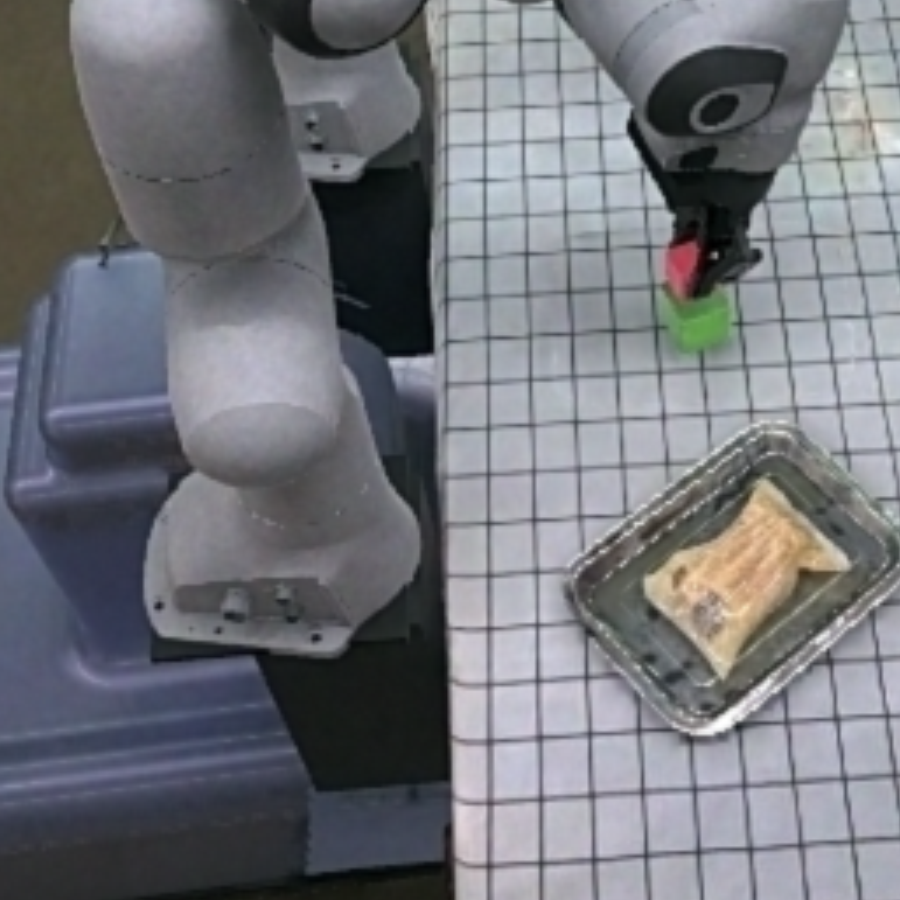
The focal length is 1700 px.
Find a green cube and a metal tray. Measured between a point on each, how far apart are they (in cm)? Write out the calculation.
Green cube: pixel (716, 309), depth ≈ 148.0 cm
Metal tray: pixel (838, 506), depth ≈ 141.0 cm
Offset in the image plane ≈ 18.9 cm
Depth offset = 148.0 - 141.0 = 7.0 cm
Distance = √(offset in the image plane² + depth offset²) = √(18.9² + 7.0²) = 20.2 cm
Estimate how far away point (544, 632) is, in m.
1.35
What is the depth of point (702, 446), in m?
1.45
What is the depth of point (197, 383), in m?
1.05
